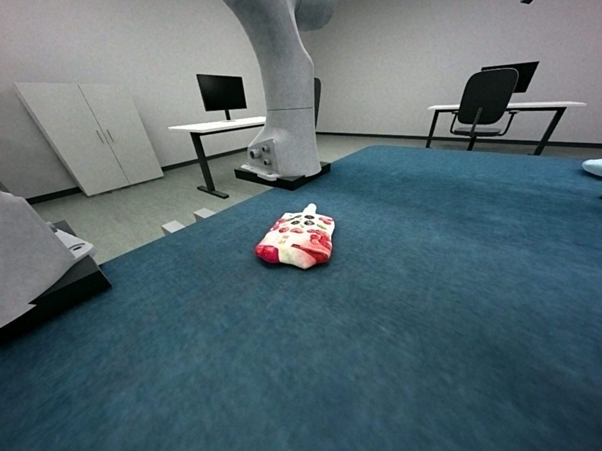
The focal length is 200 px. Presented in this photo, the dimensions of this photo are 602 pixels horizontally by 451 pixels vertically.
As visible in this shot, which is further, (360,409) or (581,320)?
(581,320)

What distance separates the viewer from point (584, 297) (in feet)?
0.62

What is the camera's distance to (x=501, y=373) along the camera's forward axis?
14.0cm

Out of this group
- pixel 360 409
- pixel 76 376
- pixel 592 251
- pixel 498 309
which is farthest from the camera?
pixel 592 251

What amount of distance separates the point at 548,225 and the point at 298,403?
41.1cm

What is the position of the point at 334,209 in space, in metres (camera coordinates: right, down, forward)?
(0.061, -0.029, 0.363)

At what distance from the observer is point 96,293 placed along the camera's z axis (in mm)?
216

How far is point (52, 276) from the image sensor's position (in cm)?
19.9

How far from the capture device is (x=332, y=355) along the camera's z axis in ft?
0.51

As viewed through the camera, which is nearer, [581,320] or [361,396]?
[361,396]

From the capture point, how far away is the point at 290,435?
119 millimetres

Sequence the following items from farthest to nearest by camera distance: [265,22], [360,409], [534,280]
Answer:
1. [265,22]
2. [534,280]
3. [360,409]

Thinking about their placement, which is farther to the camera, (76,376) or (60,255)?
(60,255)

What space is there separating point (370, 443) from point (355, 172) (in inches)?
20.28

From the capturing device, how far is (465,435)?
0.12m

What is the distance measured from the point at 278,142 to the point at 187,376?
16.12 inches

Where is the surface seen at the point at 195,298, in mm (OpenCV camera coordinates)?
(-111, 76, 209)

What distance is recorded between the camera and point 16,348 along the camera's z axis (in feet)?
0.56

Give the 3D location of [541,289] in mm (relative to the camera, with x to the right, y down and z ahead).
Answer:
(237, 64, 197)

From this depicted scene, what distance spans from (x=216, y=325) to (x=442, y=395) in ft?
0.59

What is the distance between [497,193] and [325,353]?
0.46m

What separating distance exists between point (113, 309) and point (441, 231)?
16.16 inches

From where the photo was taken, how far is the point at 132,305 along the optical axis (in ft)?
0.67
